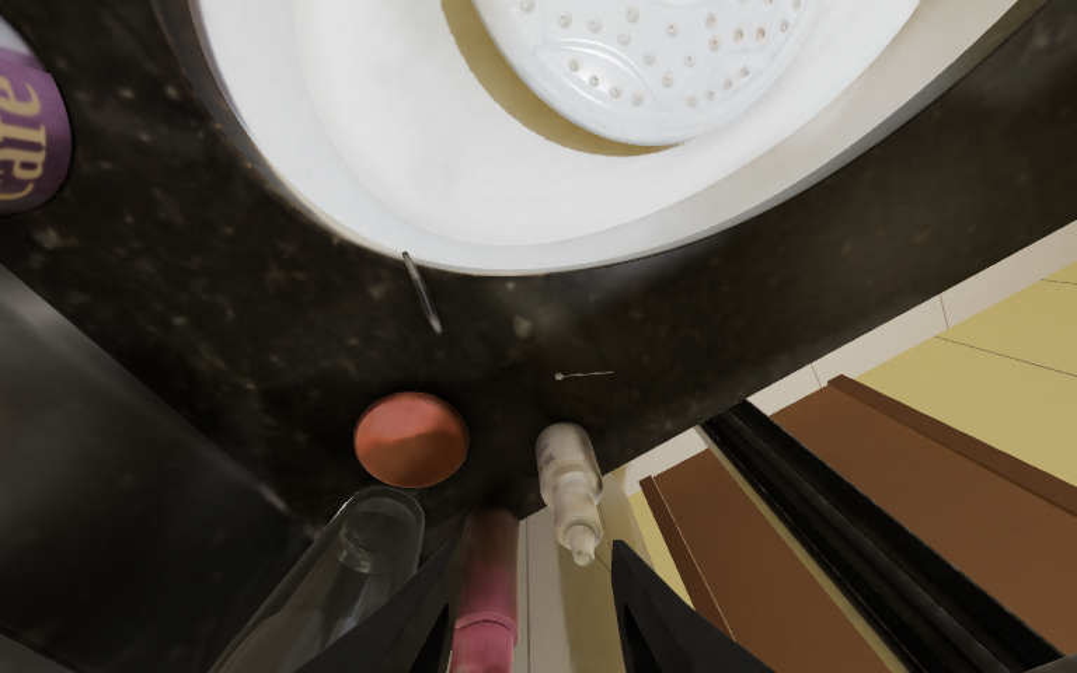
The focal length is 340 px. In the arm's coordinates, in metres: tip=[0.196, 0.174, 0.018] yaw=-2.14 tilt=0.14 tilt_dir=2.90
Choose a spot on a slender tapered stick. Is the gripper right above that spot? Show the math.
Slender tapered stick: at (424, 302)
Where the gripper would land: (530, 405)
Error right in the picture ≈ -0.048 m
Error up in the picture ≈ 0.058 m
Picture right, in the arm's axes = (cos(yaw), sin(yaw)) = (cos(-2.14), sin(-2.14)) = (-0.539, -0.842)
Picture up, in the arm's axes = (-sin(yaw), cos(yaw)) = (0.842, -0.539)
Move = error right · picture right + error up · picture up = -0.048 · (-0.539, -0.842) + 0.058 · (0.842, -0.539) = (0.075, 0.009) m
Target = tip + move = (0.196, 0.174) + (0.075, 0.009) = (0.271, 0.183) m
Distance to move = √(0.075² + 0.009²) = 0.076 m
Lined up (within 0.02 m)? 0.076 ≥ 0.02, so no
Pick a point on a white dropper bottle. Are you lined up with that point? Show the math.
White dropper bottle: at (563, 443)
Where the gripper would land: (530, 405)
Error right in the picture ≈ 0.016 m
Error up in the picture ≈ -0.011 m
Picture right, in the arm's axes = (cos(yaw), sin(yaw)) = (cos(-2.14), sin(-2.14)) = (-0.539, -0.842)
Picture up, in the arm's axes = (-sin(yaw), cos(yaw)) = (0.842, -0.539)
Move = error right · picture right + error up · picture up = 0.016 · (-0.539, -0.842) + (-0.011) · (0.842, -0.539) = (-0.018, -0.008) m
Target = tip + move = (0.196, 0.174) + (-0.018, -0.008) = (0.178, 0.166) m
Distance to move = √((-0.018)² + (-0.008)²) = 0.01970 m
Lined up (within 0.02 m)? 0.01970 < 0.02, so yes
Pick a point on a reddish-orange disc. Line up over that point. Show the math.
Reddish-orange disc: at (432, 447)
Where the gripper would land: (530, 405)
Error right in the picture ≈ -0.049 m
Error up in the picture ≈ -0.016 m
Picture right, in the arm's axes = (cos(yaw), sin(yaw)) = (cos(-2.14), sin(-2.14)) = (-0.539, -0.842)
Picture up, in the arm's axes = (-sin(yaw), cos(yaw)) = (0.842, -0.539)
Move = error right · picture right + error up · picture up = -0.049 · (-0.539, -0.842) + (-0.016) · (0.842, -0.539) = (0.013, 0.050) m
Target = tip + move = (0.196, 0.174) + (0.013, 0.050) = (0.209, 0.224) m
Distance to move = √(0.013² + 0.050²) = 0.052 m
Lined up before the move (within 0.02 m)? 0.052 ≥ 0.02, so no
